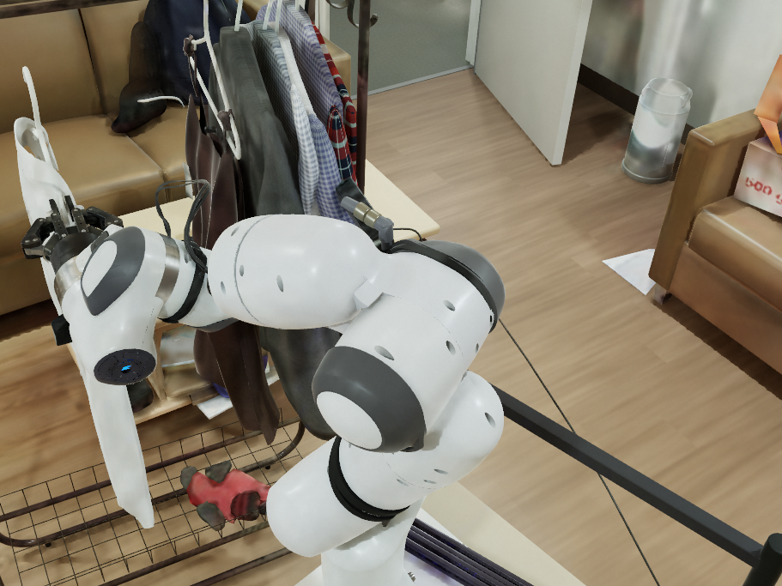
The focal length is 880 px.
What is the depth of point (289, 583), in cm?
222.7
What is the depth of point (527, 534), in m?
2.382
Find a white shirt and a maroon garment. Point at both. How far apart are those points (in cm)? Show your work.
White shirt: pixel (132, 480), depth ≈ 141.6 cm
Maroon garment: pixel (200, 162), depth ≈ 168.6 cm
Difference across the image ≈ 55.7 cm
Depth difference = 168.6 − 141.6 = 27.0 cm
Total distance = √(difference across the image² + depth difference²) = √(55.7² + 27.0²) = 61.9 cm
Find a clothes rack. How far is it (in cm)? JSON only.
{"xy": [216, 543], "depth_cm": 210.6}
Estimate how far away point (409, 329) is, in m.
0.751
